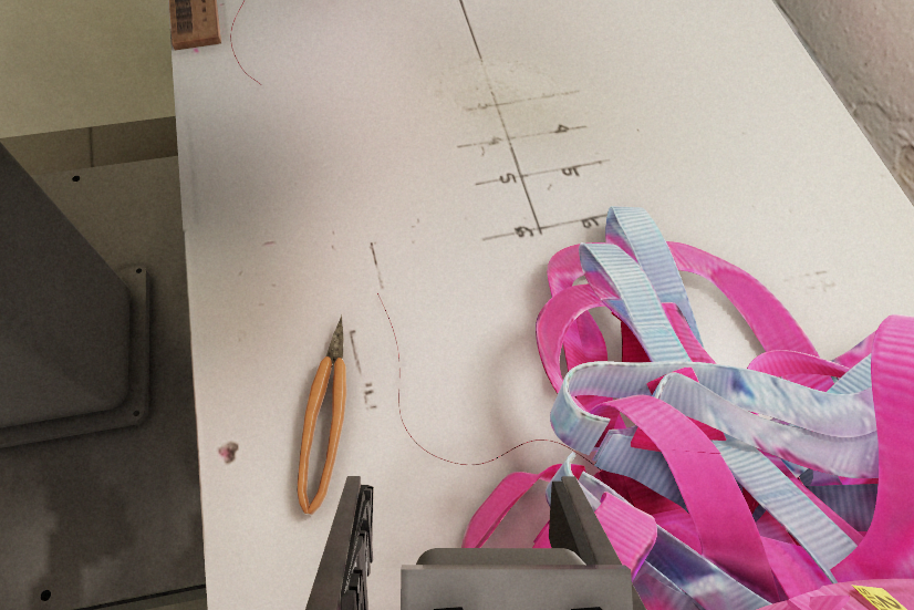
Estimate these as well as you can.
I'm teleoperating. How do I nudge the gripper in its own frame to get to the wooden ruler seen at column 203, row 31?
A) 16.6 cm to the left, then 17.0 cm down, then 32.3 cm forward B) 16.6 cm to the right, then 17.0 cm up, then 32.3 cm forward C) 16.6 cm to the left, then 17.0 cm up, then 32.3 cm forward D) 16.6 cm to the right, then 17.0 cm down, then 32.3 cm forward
C)
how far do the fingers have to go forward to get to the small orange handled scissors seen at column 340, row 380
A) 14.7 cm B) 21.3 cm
A)
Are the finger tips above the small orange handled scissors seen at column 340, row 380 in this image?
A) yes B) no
B)
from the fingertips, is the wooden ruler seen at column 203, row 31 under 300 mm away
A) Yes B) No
B)
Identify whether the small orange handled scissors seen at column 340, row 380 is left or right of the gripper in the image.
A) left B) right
A)
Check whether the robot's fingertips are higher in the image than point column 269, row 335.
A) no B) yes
A)
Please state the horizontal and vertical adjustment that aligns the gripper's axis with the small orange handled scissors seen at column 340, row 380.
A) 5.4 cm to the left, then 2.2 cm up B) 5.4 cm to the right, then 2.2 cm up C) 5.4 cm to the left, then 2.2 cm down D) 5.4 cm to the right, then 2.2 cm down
C)
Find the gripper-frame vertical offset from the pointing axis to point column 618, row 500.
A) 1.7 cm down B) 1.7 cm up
A)
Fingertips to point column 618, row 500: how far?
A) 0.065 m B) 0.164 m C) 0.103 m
A)
